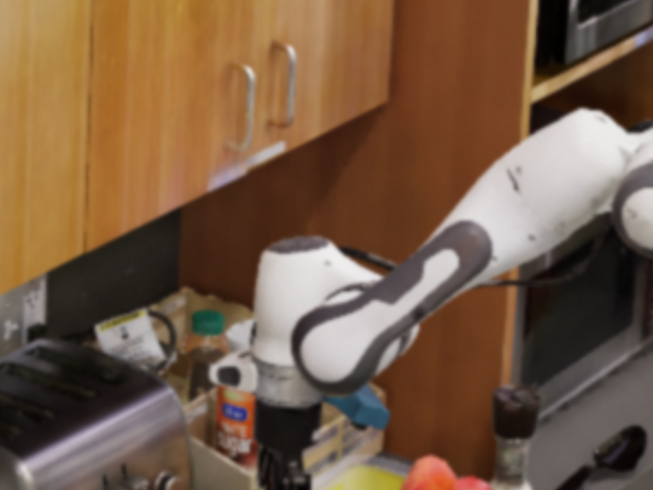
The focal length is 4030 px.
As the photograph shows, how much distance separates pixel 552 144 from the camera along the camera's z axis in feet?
13.74

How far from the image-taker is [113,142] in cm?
438.2

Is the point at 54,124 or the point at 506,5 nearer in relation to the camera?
the point at 54,124

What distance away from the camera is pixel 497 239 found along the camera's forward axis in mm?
4207

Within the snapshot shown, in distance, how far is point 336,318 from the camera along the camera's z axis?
425.1cm

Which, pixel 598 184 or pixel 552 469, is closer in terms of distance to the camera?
pixel 598 184

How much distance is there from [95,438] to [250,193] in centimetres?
54.5

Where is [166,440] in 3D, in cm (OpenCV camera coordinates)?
(-18.6, 22.7, 468.9)

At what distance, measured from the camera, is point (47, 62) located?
4240 mm

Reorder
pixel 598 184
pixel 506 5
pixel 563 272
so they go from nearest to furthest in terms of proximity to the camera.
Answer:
pixel 598 184
pixel 506 5
pixel 563 272

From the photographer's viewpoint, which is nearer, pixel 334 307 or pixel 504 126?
pixel 334 307

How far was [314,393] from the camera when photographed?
172.98 inches

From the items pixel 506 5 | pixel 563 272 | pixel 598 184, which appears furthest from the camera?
pixel 563 272

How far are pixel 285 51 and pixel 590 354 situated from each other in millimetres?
766

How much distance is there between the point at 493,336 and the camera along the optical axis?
4889 mm

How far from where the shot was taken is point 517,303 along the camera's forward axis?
195.58 inches

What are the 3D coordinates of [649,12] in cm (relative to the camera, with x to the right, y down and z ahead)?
(39.7, -28.6, 493.7)

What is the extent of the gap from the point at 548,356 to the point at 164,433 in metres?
0.62

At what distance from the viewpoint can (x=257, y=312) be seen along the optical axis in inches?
172.49

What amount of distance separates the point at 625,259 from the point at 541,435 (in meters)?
0.27

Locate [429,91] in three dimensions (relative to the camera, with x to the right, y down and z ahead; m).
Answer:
(0.123, -0.184, 4.828)

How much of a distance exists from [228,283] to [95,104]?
2.630 ft

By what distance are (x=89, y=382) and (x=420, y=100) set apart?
533 mm
